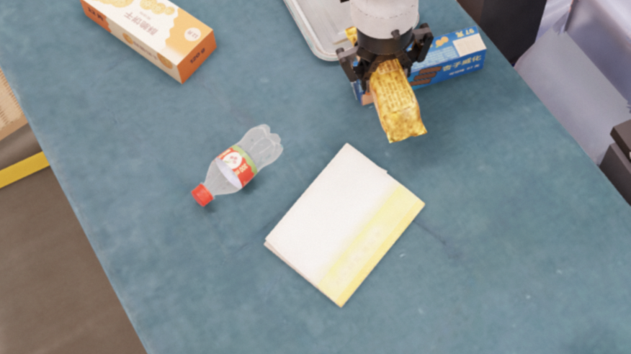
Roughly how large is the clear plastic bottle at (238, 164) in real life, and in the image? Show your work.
True size ≈ 13.1 cm
Edge pixels: (208, 190), (276, 133)
Apparent size = sqrt((276 - 208)^2 + (190 - 133)^2) = 89 px
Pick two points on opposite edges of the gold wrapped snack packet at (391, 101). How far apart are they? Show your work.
True size ≈ 5.9 cm
Edge pixels: (376, 107), (414, 94)
Apparent size = sqrt((414 - 376)^2 + (107 - 94)^2) = 40 px
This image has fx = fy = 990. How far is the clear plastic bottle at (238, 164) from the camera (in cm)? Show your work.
Distance from the camera = focal length * true size / apparent size = 990 * 13.1 / 89 = 145.7 cm
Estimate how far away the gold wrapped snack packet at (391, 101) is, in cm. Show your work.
Distance from the camera = focal length * true size / apparent size = 990 * 5.9 / 40 = 146.0 cm
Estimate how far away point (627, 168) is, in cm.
146.1
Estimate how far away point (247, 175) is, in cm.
145.4
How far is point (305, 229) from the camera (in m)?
1.433
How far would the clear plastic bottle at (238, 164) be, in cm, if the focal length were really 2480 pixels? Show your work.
Distance from the camera = focal length * true size / apparent size = 2480 * 13.1 / 89 = 365.0 cm
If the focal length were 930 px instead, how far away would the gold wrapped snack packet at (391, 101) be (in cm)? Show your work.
Distance from the camera = focal length * true size / apparent size = 930 * 5.9 / 40 = 137.2 cm
